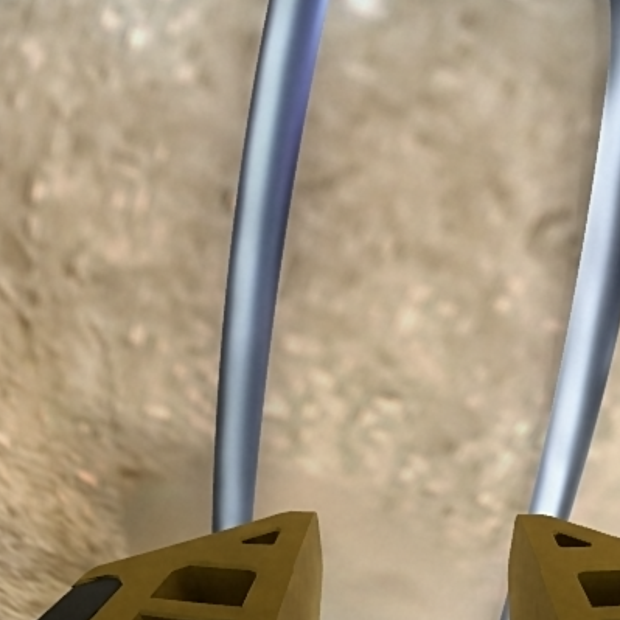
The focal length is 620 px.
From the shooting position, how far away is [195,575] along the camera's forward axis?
0.071m

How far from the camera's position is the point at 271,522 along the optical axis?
84 mm

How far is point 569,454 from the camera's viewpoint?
131 mm

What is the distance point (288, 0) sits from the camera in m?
0.104

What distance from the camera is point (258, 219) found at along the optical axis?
0.399ft

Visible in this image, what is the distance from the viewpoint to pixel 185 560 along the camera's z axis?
0.071 meters

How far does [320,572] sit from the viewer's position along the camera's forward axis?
9.2cm

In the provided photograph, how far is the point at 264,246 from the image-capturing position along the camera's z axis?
0.124 meters

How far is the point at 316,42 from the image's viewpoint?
11.0 centimetres
